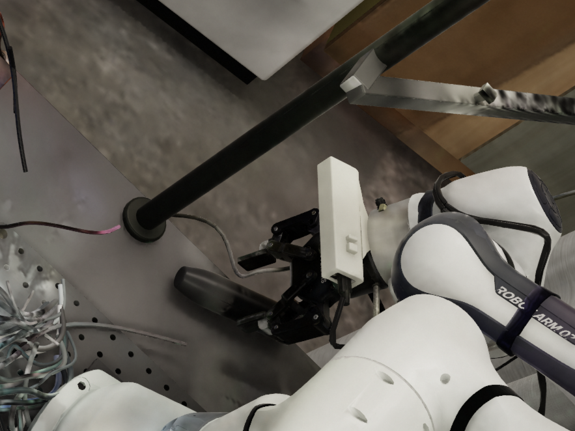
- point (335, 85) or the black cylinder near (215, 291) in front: Point (335, 85)
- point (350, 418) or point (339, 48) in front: Point (350, 418)
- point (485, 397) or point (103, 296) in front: Point (485, 397)
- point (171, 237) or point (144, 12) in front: Point (171, 237)
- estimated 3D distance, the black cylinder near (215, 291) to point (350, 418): 0.49 m
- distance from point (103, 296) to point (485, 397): 0.53 m
